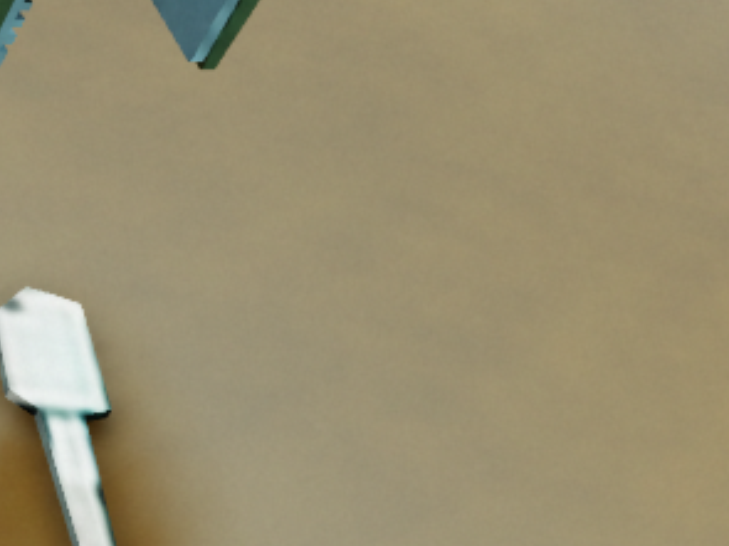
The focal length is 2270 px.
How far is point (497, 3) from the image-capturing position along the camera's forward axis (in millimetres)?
751

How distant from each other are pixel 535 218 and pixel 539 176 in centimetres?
2.2

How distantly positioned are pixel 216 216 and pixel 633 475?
0.425 ft

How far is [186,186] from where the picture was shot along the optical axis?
607 mm

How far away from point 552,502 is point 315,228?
101mm

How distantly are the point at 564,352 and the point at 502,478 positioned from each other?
6.2 cm

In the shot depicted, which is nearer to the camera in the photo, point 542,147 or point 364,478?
point 364,478

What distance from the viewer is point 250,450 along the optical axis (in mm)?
543

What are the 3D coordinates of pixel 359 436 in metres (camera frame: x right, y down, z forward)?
(-0.001, 0.040, 0.564)

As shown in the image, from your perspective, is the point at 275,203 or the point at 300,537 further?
the point at 275,203

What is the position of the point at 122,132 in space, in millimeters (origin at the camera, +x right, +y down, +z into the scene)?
(-65, -38, 612)

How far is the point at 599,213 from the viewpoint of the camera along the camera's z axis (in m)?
0.685

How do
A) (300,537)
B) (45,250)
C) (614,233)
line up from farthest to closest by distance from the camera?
(614,233) > (45,250) > (300,537)

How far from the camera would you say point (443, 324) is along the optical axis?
61.2 centimetres

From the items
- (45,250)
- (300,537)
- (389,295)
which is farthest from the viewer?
(389,295)

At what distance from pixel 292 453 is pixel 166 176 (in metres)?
0.097

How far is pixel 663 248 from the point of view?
687 millimetres

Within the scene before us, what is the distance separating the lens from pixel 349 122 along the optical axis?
0.663m

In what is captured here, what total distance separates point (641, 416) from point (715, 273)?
0.278 ft

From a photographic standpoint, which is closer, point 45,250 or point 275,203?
point 45,250

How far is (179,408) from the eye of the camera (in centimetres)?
54.2

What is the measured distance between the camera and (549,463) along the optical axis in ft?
1.932

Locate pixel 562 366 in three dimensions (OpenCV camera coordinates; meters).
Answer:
(0.054, 0.026, 0.621)
